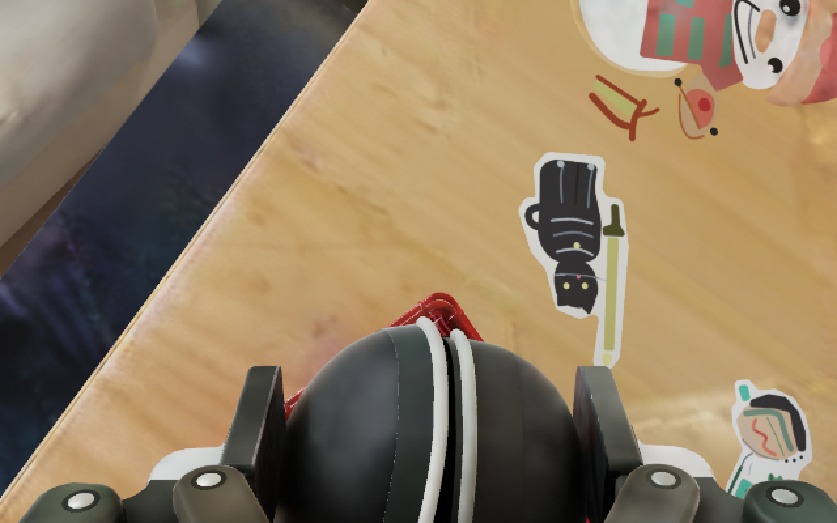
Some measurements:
Before grasping, in my camera's picture, do I need to go up or down to point straight at point (827, 445)? In the wrist camera image, pointing straight at point (827, 445) requires the gripper to move down.
What's the lateral misalignment of point (551, 175) relative to the jaws? The horizontal offset in the image from the tool tip to point (551, 175) is 2.2 inches to the right.
How far must the arm move sideways so the gripper is aligned with point (88, 470)? The side offset from the fingertips to point (88, 470) works out to 5.1 inches to the left.
remaining end effector advance to point (827, 445)? Along where the gripper points, the separation between its tips and point (827, 445) is 7.2 inches.
L/R offset to point (827, 445) from the tips? The horizontal offset in the image from the tool tip to point (827, 445) is 7.0 inches to the right.
